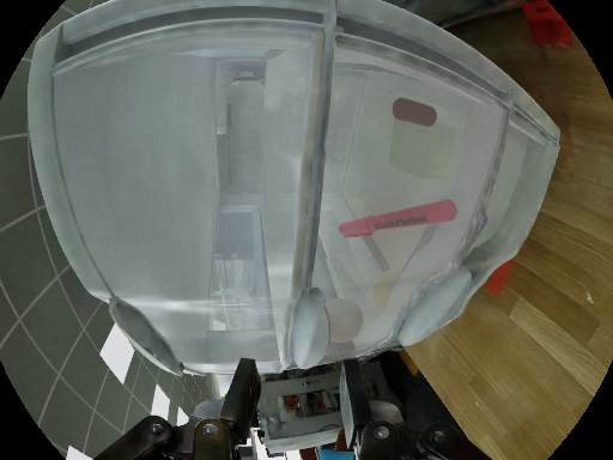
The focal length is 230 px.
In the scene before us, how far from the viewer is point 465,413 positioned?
6.98 inches

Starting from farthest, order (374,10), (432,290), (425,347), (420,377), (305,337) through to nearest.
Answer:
1. (420,377)
2. (425,347)
3. (432,290)
4. (305,337)
5. (374,10)

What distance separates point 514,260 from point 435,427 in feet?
0.644

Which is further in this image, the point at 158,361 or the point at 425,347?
the point at 425,347

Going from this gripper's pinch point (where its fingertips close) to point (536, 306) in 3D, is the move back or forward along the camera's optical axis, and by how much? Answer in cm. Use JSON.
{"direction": "forward", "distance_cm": 2.9}

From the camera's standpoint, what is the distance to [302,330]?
0.323 feet

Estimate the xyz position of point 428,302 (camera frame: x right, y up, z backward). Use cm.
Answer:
(7.4, -4.4, -12.2)

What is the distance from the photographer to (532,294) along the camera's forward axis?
5.20 inches

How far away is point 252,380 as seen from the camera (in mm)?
81

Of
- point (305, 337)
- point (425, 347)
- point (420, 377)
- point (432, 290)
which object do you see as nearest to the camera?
point (305, 337)

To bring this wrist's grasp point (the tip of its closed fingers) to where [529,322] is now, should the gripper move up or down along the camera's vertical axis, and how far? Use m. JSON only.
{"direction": "down", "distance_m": 0.018}

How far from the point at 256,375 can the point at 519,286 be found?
235 mm

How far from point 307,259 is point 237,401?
0.060m

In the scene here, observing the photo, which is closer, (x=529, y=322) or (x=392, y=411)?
(x=392, y=411)

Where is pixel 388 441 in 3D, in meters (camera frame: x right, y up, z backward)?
(0.025, -0.064, -0.045)

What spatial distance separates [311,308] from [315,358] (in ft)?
0.138

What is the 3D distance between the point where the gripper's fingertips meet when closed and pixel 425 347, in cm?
28.0

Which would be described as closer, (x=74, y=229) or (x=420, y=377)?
(x=74, y=229)

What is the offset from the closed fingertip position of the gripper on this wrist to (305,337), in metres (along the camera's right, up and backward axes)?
(0.002, 0.022, 0.001)

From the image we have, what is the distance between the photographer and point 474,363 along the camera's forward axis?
18.8 centimetres

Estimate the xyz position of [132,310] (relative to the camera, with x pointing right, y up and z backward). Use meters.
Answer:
(-0.078, -0.036, -0.077)

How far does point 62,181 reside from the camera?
0.038m

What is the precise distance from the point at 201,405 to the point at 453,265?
130 mm

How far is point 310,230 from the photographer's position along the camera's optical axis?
6.9 cm

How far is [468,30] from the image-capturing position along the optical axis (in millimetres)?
146

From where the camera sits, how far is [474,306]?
20.3cm

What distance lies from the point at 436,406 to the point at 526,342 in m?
1.480
